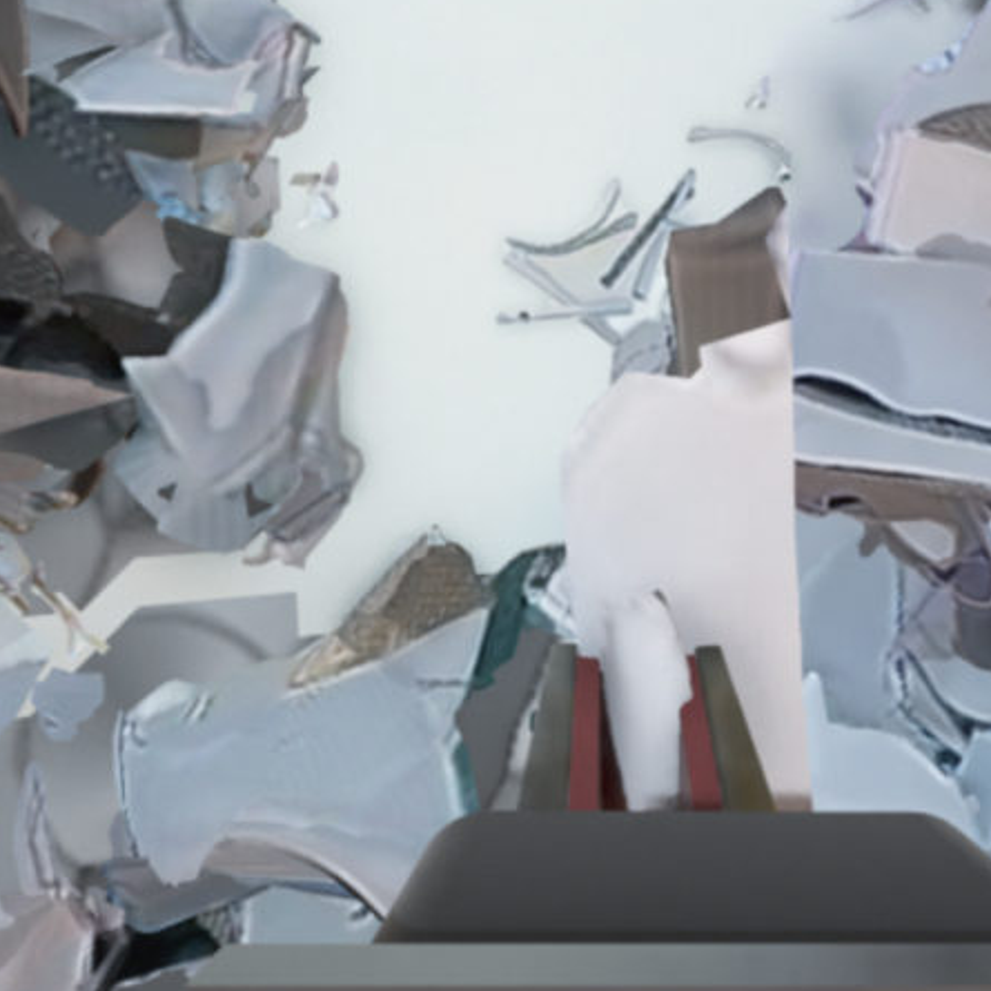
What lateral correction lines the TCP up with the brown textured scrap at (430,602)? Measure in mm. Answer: 81 mm to the left.
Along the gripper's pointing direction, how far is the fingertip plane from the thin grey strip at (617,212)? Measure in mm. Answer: About 318 mm.
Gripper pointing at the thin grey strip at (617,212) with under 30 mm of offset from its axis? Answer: No.
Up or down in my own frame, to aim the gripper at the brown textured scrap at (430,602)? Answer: Down.
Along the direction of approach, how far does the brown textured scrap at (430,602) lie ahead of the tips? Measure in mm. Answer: About 237 mm.
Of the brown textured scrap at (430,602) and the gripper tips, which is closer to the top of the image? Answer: The brown textured scrap at (430,602).
